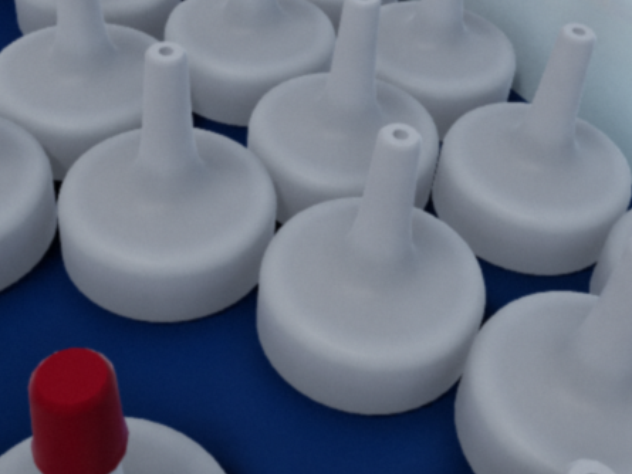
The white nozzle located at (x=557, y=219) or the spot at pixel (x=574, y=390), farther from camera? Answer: Probably the white nozzle located at (x=557, y=219).
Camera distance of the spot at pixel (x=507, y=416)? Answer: The spot at pixel (x=507, y=416) sits about 11.6 cm away.
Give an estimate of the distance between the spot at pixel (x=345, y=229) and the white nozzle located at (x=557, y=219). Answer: About 3.4 cm, straight-line.
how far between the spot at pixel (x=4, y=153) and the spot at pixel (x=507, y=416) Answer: About 8.2 cm.
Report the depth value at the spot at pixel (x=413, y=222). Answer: 13.8 cm.
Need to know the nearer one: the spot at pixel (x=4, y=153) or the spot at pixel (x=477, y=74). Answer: Looks like the spot at pixel (x=4, y=153).
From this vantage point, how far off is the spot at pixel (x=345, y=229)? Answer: The camera is 13.5 cm from the spot at pixel (x=345, y=229).
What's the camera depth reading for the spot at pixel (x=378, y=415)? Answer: The camera is 12.9 cm from the spot at pixel (x=378, y=415).
